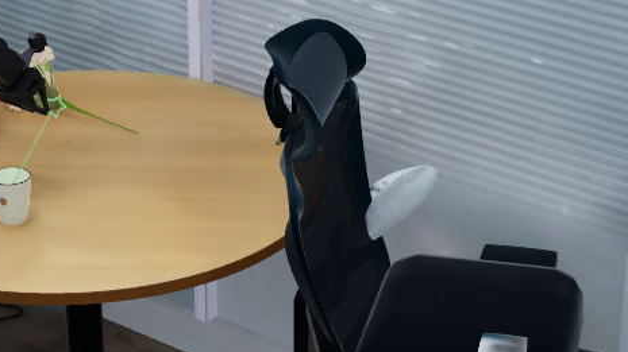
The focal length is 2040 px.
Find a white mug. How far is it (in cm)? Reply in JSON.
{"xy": [16, 193], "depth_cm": 381.9}
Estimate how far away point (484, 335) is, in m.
3.485
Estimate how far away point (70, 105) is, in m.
4.280
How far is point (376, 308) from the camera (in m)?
3.782
